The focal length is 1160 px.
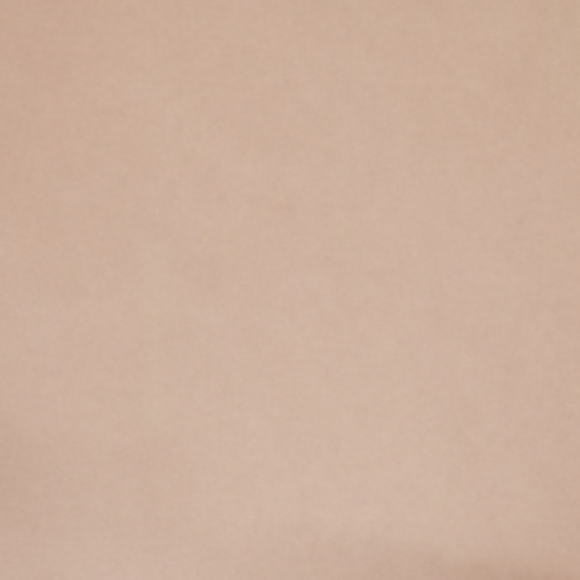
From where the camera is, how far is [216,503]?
1.098 feet

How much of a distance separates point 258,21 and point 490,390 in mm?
141

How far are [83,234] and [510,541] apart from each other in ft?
0.520

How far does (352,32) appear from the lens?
1.260 feet

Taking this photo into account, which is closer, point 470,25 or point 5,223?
point 5,223

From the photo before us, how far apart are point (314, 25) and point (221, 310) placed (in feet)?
0.332

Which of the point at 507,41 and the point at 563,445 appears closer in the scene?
the point at 563,445

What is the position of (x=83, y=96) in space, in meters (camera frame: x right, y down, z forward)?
(-0.066, -0.061, 0.374)

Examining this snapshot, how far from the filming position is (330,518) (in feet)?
1.097

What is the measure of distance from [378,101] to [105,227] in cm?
9.6

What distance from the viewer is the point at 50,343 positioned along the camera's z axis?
34.8 cm

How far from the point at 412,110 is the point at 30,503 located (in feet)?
0.561

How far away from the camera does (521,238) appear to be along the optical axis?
364mm

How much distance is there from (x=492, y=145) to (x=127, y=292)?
0.408 feet

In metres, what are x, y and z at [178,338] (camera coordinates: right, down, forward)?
(-0.034, 0.015, 0.350)

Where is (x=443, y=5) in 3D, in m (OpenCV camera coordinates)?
(0.050, -0.093, 0.388)

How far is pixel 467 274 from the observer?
35.9 cm

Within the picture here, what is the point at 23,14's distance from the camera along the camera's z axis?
382 millimetres

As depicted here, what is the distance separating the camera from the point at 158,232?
360mm

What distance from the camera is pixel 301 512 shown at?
0.335 metres

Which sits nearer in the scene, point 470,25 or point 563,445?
point 563,445
